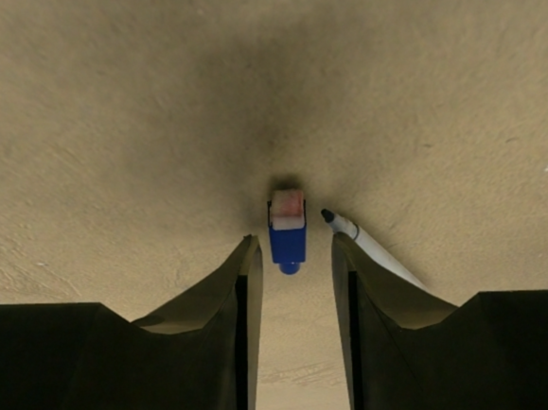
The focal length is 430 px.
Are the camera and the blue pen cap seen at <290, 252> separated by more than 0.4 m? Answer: Nope
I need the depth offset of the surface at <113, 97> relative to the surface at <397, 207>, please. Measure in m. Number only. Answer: -0.038
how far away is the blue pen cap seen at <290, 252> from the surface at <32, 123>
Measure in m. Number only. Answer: 0.087
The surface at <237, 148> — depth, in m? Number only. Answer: 0.127
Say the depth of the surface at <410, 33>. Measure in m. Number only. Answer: 0.099
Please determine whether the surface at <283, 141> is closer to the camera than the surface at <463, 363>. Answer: Nope
